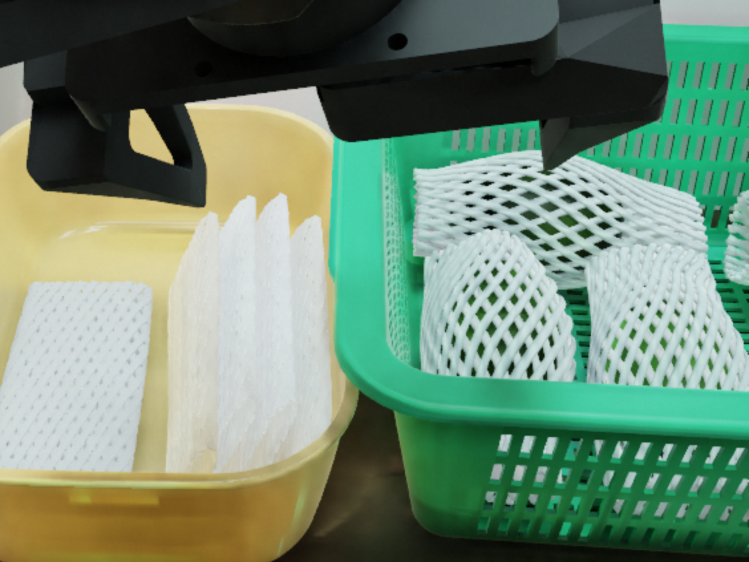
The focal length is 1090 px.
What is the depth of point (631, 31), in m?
0.223
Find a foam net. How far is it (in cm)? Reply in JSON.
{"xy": [193, 298], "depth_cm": 45.0}
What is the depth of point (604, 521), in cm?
38.7
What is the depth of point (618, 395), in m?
0.323
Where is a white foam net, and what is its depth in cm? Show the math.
Position in the image: (98, 375)
Opposite edges: (5, 366), (144, 384)
Size in the image = sqrt((144 - 5)^2 + (384 - 366)^2) = 140 px
True size: about 6.1 cm
Depth = focal length * true size / size in the image = 1090 * 6.1 / 140 = 47.5 cm
